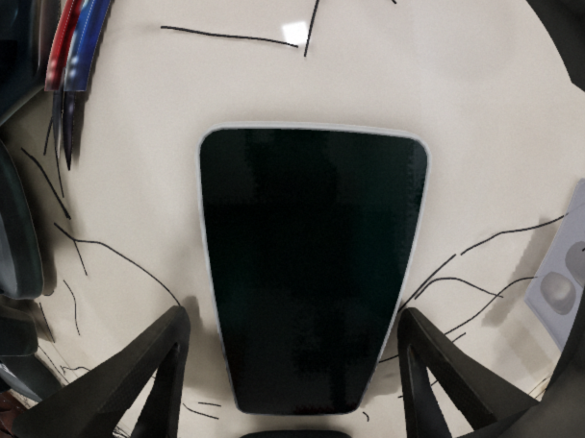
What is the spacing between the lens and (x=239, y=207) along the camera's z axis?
8.6cm

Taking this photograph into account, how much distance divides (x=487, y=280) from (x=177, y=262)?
0.154m

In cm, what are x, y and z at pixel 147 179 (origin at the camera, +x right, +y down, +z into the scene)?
(-5.7, -1.6, 9.3)

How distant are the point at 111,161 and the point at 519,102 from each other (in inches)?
6.99

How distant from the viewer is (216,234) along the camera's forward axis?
8.9 centimetres

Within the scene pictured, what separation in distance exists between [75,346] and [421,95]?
264 millimetres

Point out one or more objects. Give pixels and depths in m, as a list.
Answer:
- smartphone [311, 279]: 0.096 m

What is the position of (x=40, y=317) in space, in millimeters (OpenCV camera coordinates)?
(-199, 77, 130)

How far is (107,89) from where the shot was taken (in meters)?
0.078

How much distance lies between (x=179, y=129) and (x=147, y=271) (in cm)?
6.7

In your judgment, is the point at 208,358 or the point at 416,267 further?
the point at 208,358

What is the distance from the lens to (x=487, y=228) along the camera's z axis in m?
0.100

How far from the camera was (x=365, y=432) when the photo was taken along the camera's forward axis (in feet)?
0.564

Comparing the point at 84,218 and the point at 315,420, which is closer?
the point at 84,218

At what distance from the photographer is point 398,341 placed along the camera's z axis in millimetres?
99

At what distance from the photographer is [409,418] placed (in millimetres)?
76

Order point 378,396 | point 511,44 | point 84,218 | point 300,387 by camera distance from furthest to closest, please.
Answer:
point 378,396 → point 300,387 → point 84,218 → point 511,44

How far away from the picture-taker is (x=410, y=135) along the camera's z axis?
0.248ft
